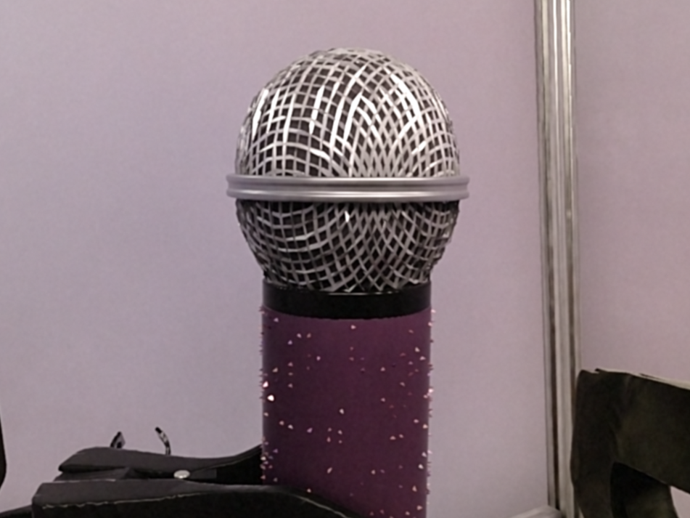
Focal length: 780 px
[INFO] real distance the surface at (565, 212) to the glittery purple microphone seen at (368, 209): 72 centimeters.
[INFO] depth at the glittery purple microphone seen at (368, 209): 15 centimeters.
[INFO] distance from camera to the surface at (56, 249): 60 centimeters.
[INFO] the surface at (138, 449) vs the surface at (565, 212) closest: The surface at (138, 449).
